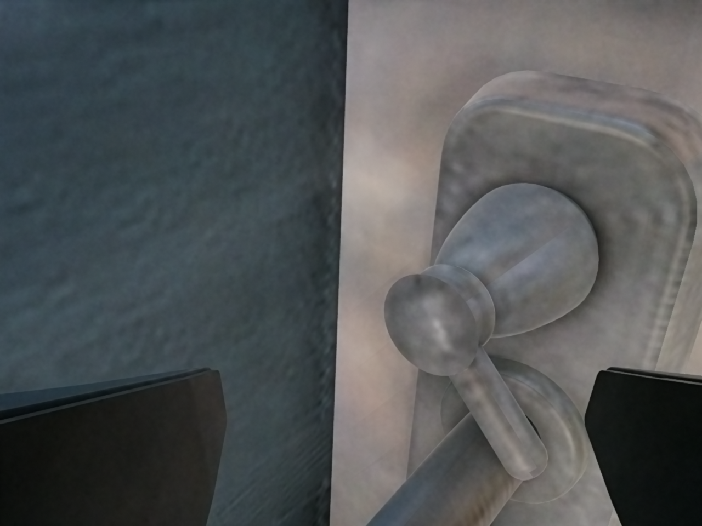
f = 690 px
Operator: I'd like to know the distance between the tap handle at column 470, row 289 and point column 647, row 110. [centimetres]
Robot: Roughly 5.2 cm.
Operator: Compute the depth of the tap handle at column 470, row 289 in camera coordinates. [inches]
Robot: 4.5 in, roughly.
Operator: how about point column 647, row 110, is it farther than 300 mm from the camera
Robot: No.
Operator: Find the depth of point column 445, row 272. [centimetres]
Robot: 11.5 cm or so.
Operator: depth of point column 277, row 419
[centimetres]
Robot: That's 21.3 cm.
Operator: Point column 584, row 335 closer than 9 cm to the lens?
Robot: No.
